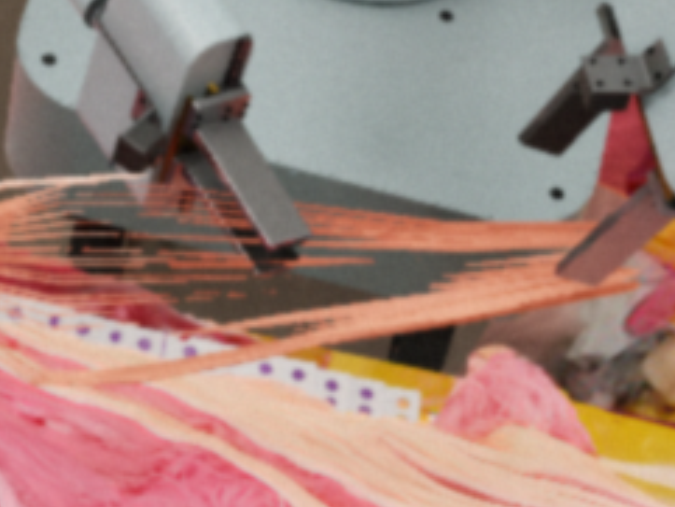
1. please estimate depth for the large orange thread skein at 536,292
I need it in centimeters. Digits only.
159
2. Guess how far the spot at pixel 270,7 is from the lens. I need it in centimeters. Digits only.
237
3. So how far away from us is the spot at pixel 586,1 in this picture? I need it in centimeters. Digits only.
244
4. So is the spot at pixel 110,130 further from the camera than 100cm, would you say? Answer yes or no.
yes
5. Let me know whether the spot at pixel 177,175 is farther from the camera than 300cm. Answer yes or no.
no
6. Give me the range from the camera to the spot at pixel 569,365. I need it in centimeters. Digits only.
263
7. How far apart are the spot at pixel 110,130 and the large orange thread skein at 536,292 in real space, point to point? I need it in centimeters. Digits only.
29
